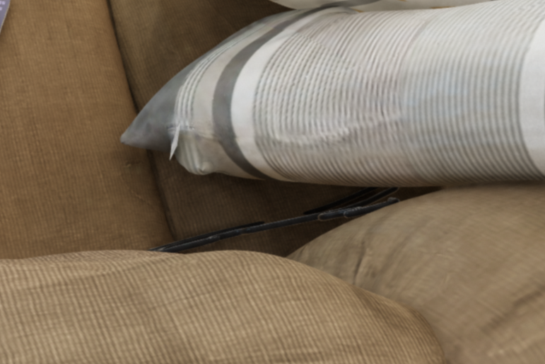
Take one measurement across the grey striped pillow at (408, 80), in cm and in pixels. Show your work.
True size ≈ 17.1 cm
Opposite edges: (408, 10), (410, 186)
Size in the image = √((410 − 408)² + (186 − 10)²) = 176 px
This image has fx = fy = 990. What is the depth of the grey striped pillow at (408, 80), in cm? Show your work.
Depth = focal length × true size / size in the image = 990 × 17.1 / 176 = 96.2 cm
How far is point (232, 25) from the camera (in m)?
1.204
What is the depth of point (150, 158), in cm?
112.2
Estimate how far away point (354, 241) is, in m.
0.818
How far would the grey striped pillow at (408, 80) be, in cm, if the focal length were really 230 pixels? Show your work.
Depth = focal length × true size / size in the image = 230 × 17.1 / 176 = 22.3 cm
